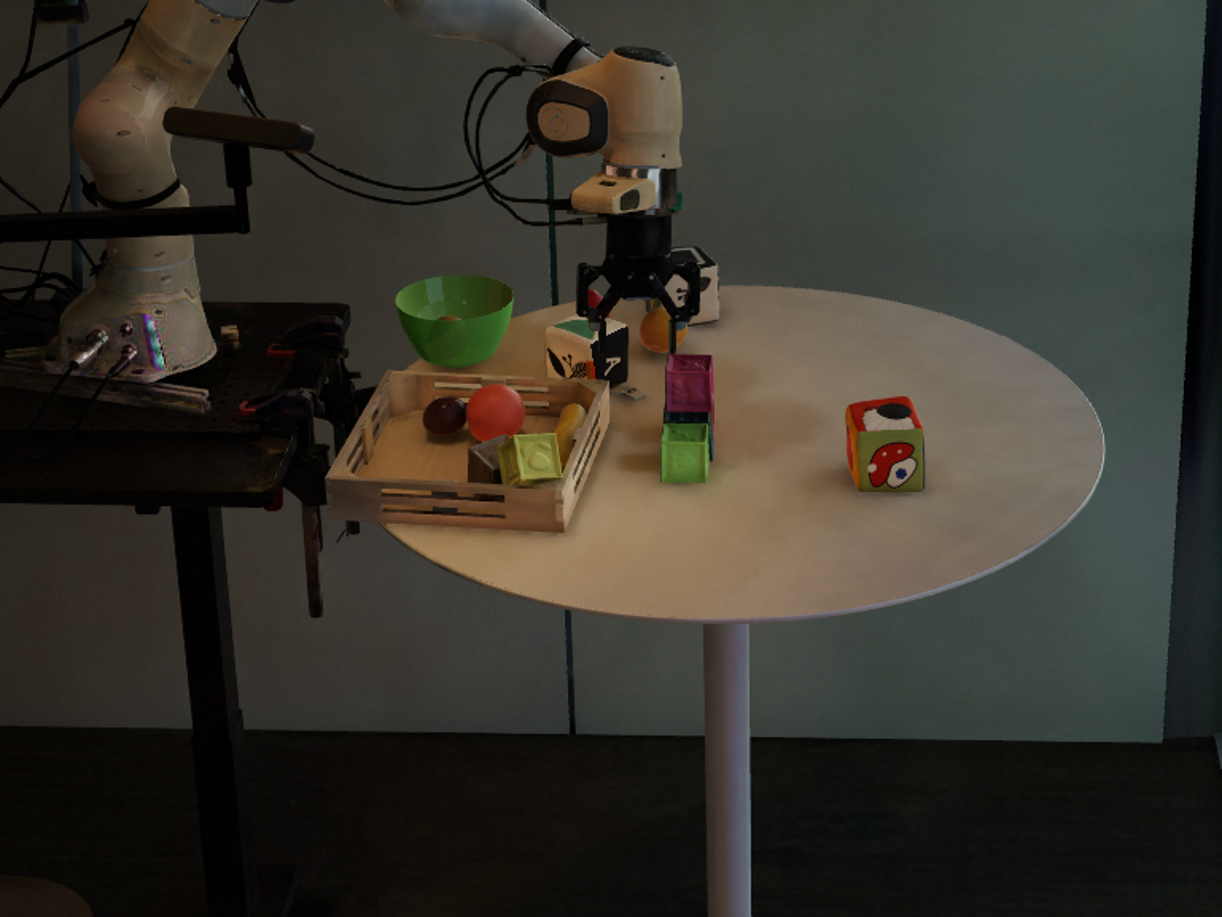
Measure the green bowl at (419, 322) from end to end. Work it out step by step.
Real size ≈ 13.7 cm
Edge pixels: (400, 321), (508, 321)
Size in pixels = 508 − 400 = 108 px
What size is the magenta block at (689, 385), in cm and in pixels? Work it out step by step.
Real size ≈ 7.2 cm
Edge pixels: (689, 355), (689, 412)
Size in pixels = 412 − 355 = 57 px
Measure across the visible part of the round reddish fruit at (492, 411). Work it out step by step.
Real size ≈ 7.0 cm
Edge pixels: (466, 417), (523, 405)
Size in pixels = √((523 − 466)² + (417 − 405)²) = 58 px
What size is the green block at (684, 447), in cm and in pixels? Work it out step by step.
Real size ≈ 7.2 cm
Edge pixels: (684, 423), (684, 482)
Size in pixels = 482 − 423 = 59 px
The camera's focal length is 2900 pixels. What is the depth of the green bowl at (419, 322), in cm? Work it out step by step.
Depth = focal length × real size / size in pixels = 2900 × 13.7 / 108 = 367.9 cm
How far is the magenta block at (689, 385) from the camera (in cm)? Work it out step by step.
Depth = focal length × real size / size in pixels = 2900 × 7.2 / 57 = 366.3 cm
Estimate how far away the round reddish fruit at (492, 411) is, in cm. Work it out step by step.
Depth = focal length × real size / size in pixels = 2900 × 7.0 / 58 = 350.0 cm
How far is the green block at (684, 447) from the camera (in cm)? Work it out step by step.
Depth = focal length × real size / size in pixels = 2900 × 7.2 / 59 = 353.9 cm
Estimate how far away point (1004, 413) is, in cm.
356.6
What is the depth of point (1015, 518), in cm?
331.9
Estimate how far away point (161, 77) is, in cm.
361.7
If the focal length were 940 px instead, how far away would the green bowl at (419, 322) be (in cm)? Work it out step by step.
Depth = focal length × real size / size in pixels = 940 × 13.7 / 108 = 119.2 cm
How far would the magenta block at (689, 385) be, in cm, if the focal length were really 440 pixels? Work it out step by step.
Depth = focal length × real size / size in pixels = 440 × 7.2 / 57 = 55.6 cm
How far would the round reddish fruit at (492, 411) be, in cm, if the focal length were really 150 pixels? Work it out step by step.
Depth = focal length × real size / size in pixels = 150 × 7.0 / 58 = 18.1 cm
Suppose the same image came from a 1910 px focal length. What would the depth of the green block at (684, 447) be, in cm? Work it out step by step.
Depth = focal length × real size / size in pixels = 1910 × 7.2 / 59 = 233.1 cm
